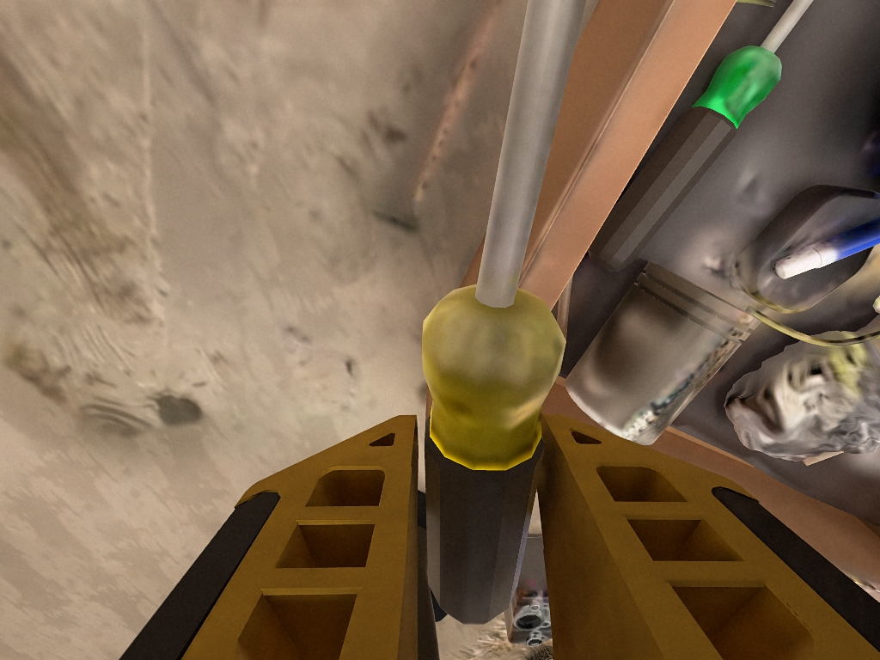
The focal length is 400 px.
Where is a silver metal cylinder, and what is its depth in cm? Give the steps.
Position in the image: (635, 395)
Edges: (607, 429), (706, 289)
Apparent span = √((706 - 607)² + (429 - 289)²) = 171 px
Actual span ≈ 7.8 cm
Depth = focal length × actual span / apparent span = 400 × 7.8 / 171 = 18.2 cm
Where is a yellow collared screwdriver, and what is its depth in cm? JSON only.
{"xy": [468, 357], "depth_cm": 5.8}
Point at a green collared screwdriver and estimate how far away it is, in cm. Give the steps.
Position in the image: (757, 67)
Edges: (683, 114), (725, 148)
Apparent span = √((725 - 683)² + (148 - 114)²) = 54 px
Actual span ≈ 2.3 cm
Depth = focal length × actual span / apparent span = 400 × 2.3 / 54 = 17.0 cm
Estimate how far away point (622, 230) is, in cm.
18.8
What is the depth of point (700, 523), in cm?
5.5
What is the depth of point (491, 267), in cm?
5.8
